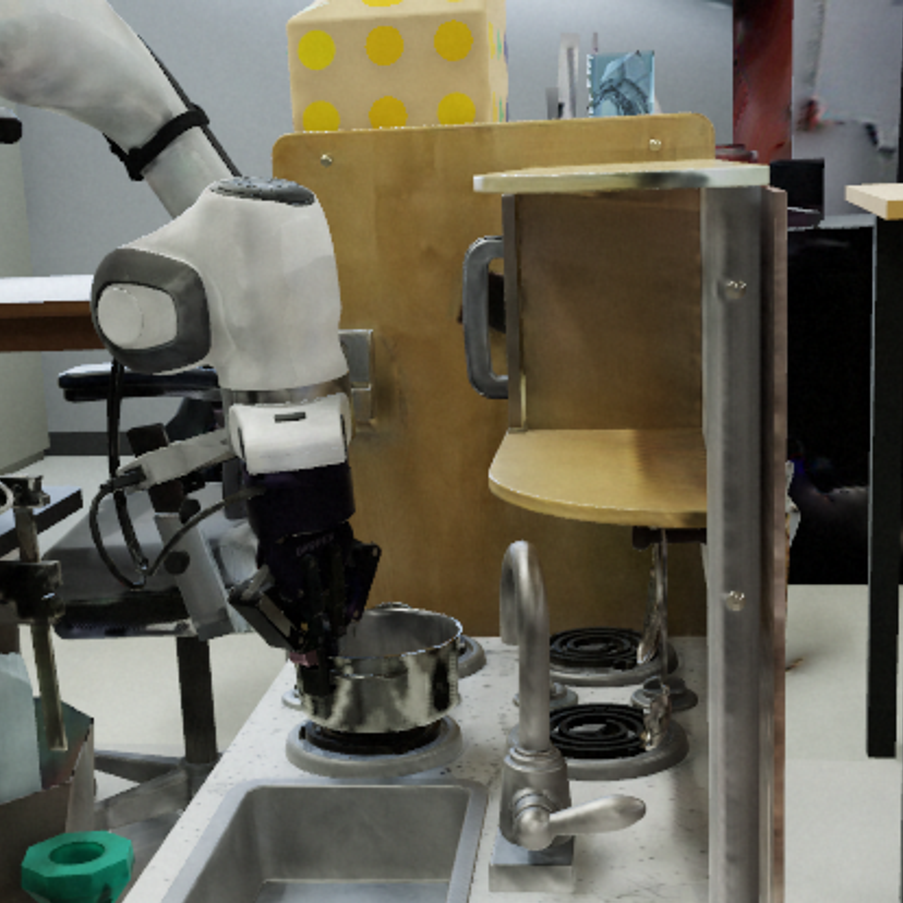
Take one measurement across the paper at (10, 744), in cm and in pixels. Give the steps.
Real span ≈ 17.6 cm
Edges: (3, 654), (15, 798)
Span in pixels = √((15 − 3)² + (798 − 654)²) = 144 px
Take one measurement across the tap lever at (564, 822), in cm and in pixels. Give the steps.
Real span ≈ 7.4 cm
Edges: (512, 822), (638, 822)
Span in pixels = 638 − 512 = 126 px
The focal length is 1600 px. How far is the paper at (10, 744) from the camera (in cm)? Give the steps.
Distance = focal length × real span ÷ span in pixels = 1600 × 17.6 ÷ 144 = 195.6 cm
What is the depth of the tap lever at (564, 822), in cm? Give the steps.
Distance = focal length × real span ÷ span in pixels = 1600 × 7.4 ÷ 126 = 94.0 cm
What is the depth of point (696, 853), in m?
1.001
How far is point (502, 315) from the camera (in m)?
1.399
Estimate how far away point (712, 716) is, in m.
0.846
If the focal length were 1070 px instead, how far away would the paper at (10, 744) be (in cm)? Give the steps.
Distance = focal length × real span ÷ span in pixels = 1070 × 17.6 ÷ 144 = 130.8 cm
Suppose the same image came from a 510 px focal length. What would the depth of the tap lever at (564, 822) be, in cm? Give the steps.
Distance = focal length × real span ÷ span in pixels = 510 × 7.4 ÷ 126 = 30.0 cm
